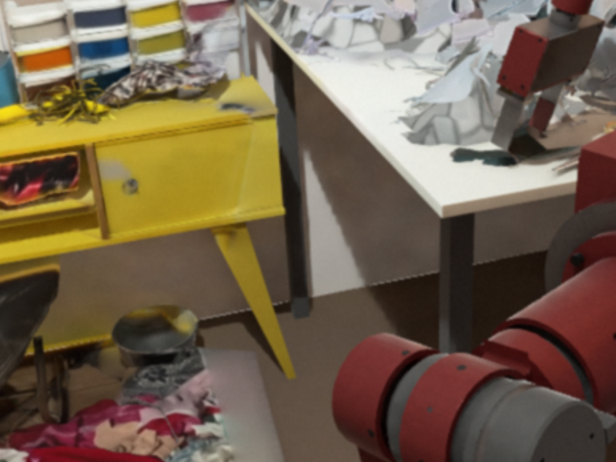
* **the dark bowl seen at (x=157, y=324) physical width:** 20 cm.
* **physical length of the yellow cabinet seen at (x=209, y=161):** 37 cm.
